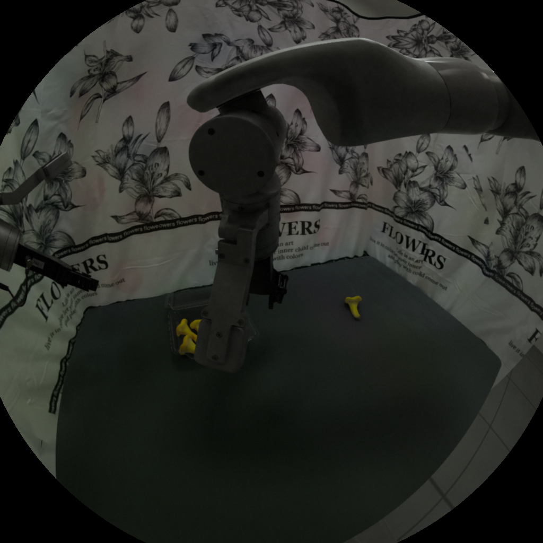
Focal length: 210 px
Distance of the spot at 105,407 from the lens? [millimeters] Answer in a sentence. Answer: By my estimate, the spot at 105,407 is 219mm from the camera.
Depth estimate for the spot at 258,241, please. [millimeters] Answer in a sentence. Answer: Seen from the camera, the spot at 258,241 lies at a depth of 195mm.
how far between the spot at 368,119 and the spot at 105,407
[millimeters] Answer in a sentence. Answer: The distance separating the spot at 368,119 and the spot at 105,407 is roughly 505mm.
